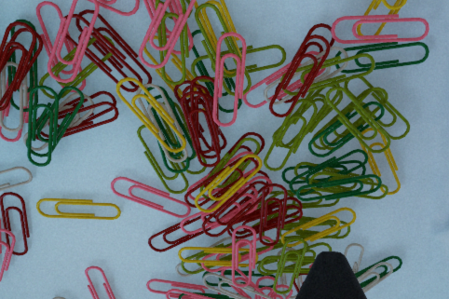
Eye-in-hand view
Horizontally speaking, is the pink paper clip at (x=49, y=71) right of the tool tip? (Y/N)
Answer: N.
Say whether the surface at (x=164, y=119) is left of the gripper. (Y/N)
Answer: Y.
Is the surface at (x=399, y=0) positioned less than 20 cm from the arm's fingertips? (Y/N)
Answer: Y.
what sideways move puts the gripper in line with the surface at (x=148, y=84) (centimeters)? Answer in a sentence.
Answer: The horizontal offset in the image from the tool tip to the surface at (x=148, y=84) is 5.3 cm left.
How far should the end effector advance along its axis to be level with the pink paper clip at (x=49, y=71) (centimeters)? Answer in a sentence.
Answer: The axial distance from the jaws to the pink paper clip at (x=49, y=71) is 7.2 cm.
